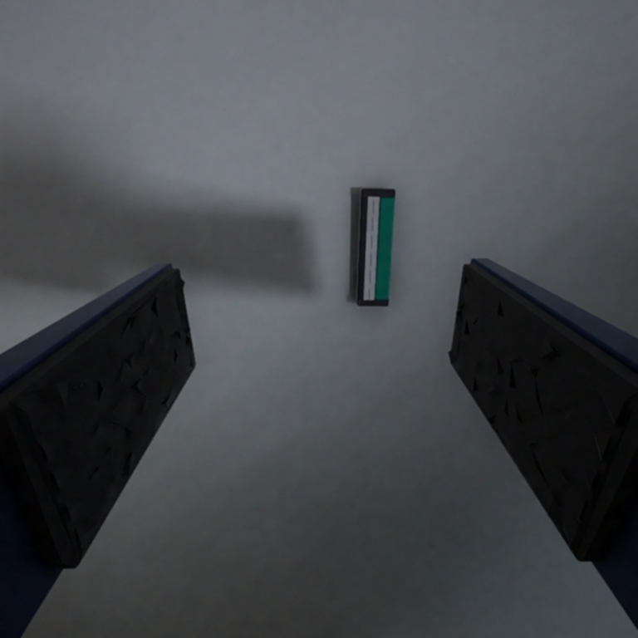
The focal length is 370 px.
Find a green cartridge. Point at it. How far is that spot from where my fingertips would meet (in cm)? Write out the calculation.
Where the fingertips would meet: at (322, 317), depth ~ 8.7 cm
Green cartridge: at (377, 248), depth ~ 12.1 cm
Ahead = object depth - fingertip depth = 12.1 - 8.7 = 3.4 cm
Right of the fingertips ~ 1.8 cm
Down from the fingertips ~ -2.3 cm
Distance = sqrt(ahead**2 + right**2 + down**2) = sqrt(3.4**2 + 1.8**2 + (-2.3)**2) = 4.5 cm
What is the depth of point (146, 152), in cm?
11.7
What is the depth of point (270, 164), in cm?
11.8
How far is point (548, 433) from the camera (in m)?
0.051
